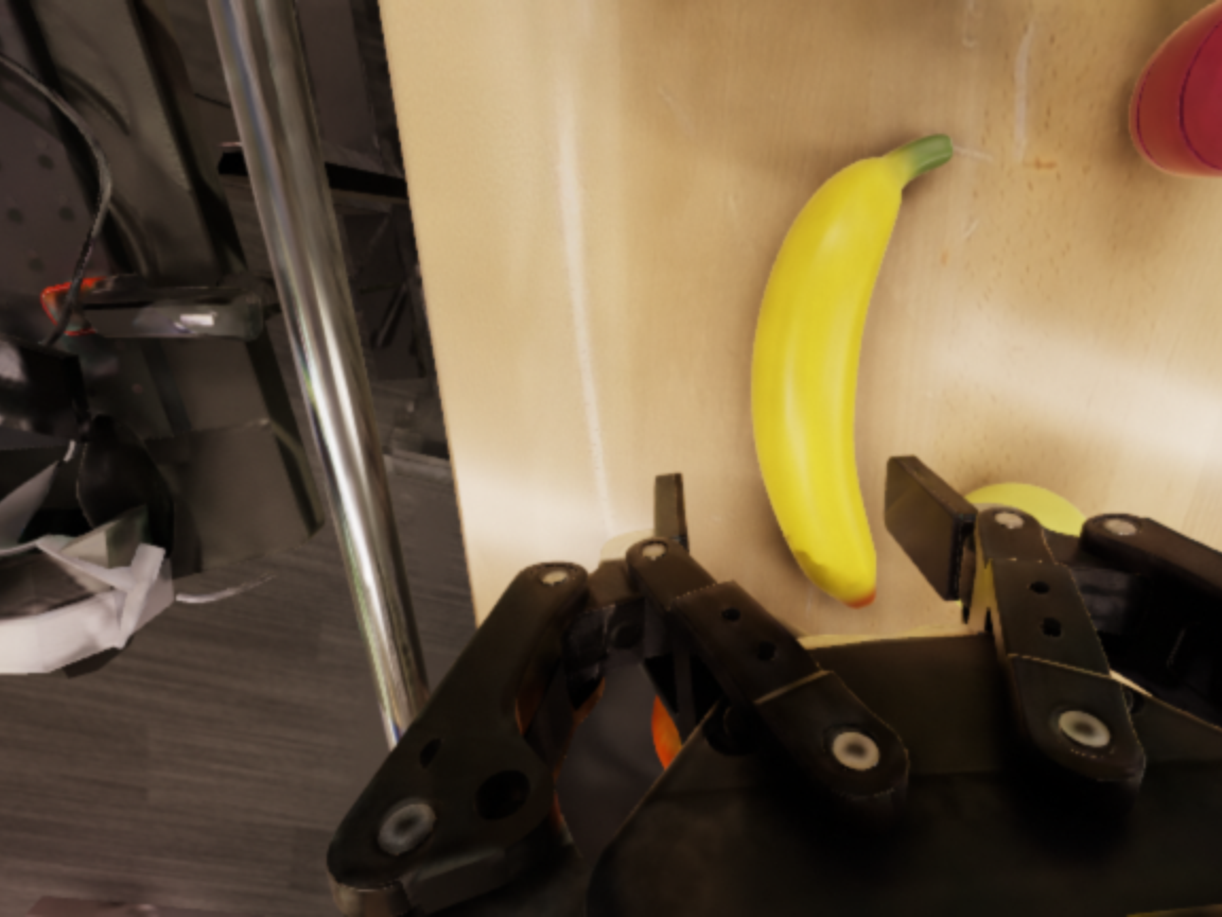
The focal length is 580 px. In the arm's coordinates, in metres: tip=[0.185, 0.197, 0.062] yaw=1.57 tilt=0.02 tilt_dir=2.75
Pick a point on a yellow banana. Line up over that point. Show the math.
Yellow banana: pixel (817, 277)
Going straight down, the gripper lands at: (739, 416)
Error right in the image ≈ 0.022 m
Error up in the image ≈ 0.055 m
Image right, in the arm's axes = (cos(yaw), sin(yaw)) = (cos(1.57), sin(1.57)) = (0.001, 1.000)
Image up, in the arm's axes = (-sin(yaw), cos(yaw)) = (-1.000, 0.001)
Move = error right × image right + error up × image up = 0.022 × (0.001, 1.000) + 0.055 × (-1.000, 0.001) = (-0.055, 0.022) m
New position = tip + move = (0.185, 0.197) + (-0.055, 0.022) = (0.130, 0.219) m
Distance to move = √((-0.055)² + 0.022²) = 0.059 m
Already lined up (within 0.02 m)? 0.059 ≥ 0.02, so no
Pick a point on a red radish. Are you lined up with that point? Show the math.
Red radish: pixel (1159, 117)
Going straight down, the gripper lands at: (739, 416)
Error right in the image ≈ 0.131 m
Error up in the image ≈ 0.095 m
Image right, in the arm's axes = (cos(yaw), sin(yaw)) = (cos(1.57), sin(1.57)) = (0.001, 1.000)
Image up, in the arm's axes = (-sin(yaw), cos(yaw)) = (-1.000, 0.001)
Move = error right × image right + error up × image up = 0.131 × (0.001, 1.000) + 0.095 × (-1.000, 0.001) = (-0.095, 0.131) m
New position = tip + move = (0.185, 0.197) + (-0.095, 0.131) = (0.090, 0.328) m
Distance to move = √((-0.095)² + 0.131²) = 0.162 m
Lined up (within 0.02 m)? 0.162 ≥ 0.02, so no
